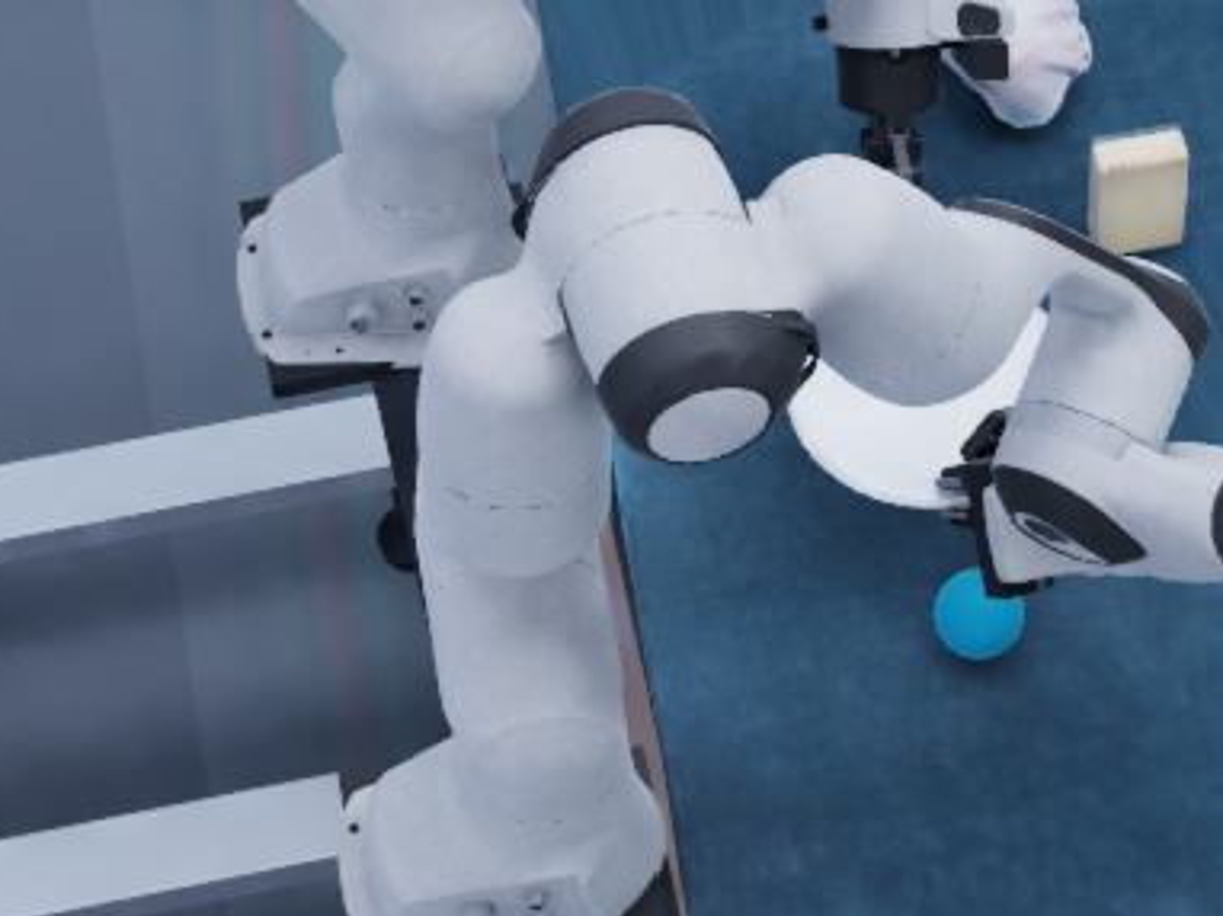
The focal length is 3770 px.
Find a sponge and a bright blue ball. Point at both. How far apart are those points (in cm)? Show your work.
Sponge: pixel (1138, 200), depth ≈ 279.1 cm
Bright blue ball: pixel (984, 629), depth ≈ 263.0 cm
Difference across the image ≈ 34.0 cm
Depth difference = 279.1 - 263.0 = 16.1 cm
Straight-line distance = √(difference across the image² + depth difference²) = √(34.0² + 16.1²) = 37.6 cm
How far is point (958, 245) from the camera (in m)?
2.092
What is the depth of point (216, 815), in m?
3.222
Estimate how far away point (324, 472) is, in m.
3.390
